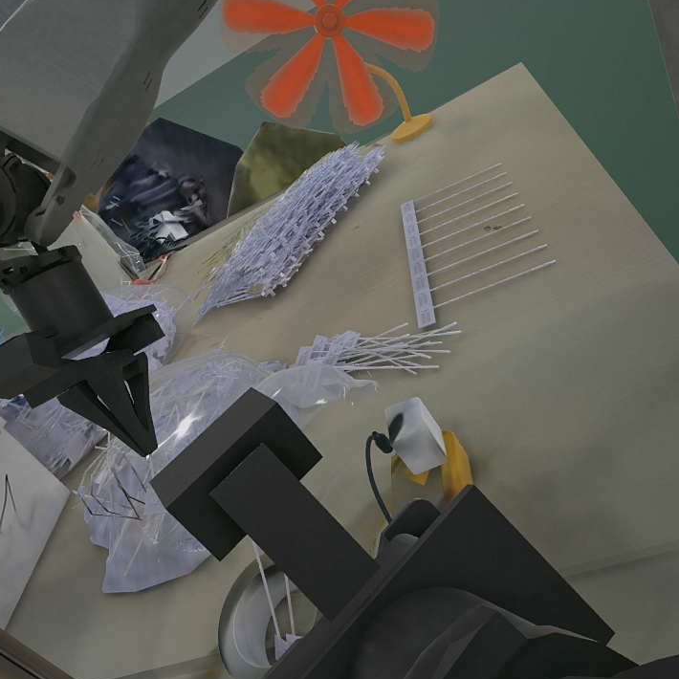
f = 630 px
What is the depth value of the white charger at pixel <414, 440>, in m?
Its depth is about 0.481 meters.
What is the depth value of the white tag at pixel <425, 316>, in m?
Its depth is about 0.726 meters.
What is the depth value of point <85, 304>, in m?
Its depth is about 0.460 meters.
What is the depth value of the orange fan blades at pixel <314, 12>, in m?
Its depth is about 1.147 meters.
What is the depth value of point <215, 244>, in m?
Its depth is about 1.383 meters.
